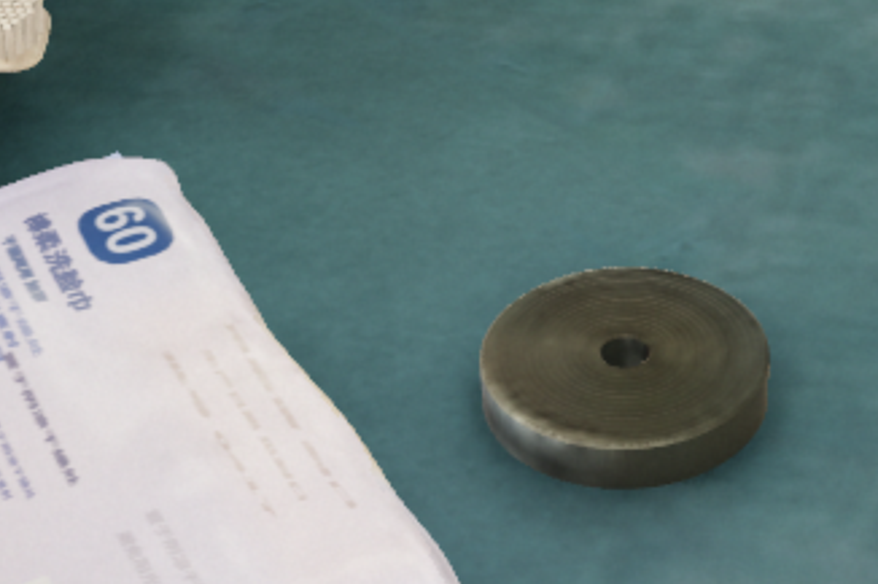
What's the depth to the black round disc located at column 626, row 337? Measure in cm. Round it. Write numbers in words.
sixty-two centimetres

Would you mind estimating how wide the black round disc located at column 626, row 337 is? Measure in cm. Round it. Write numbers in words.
eight centimetres

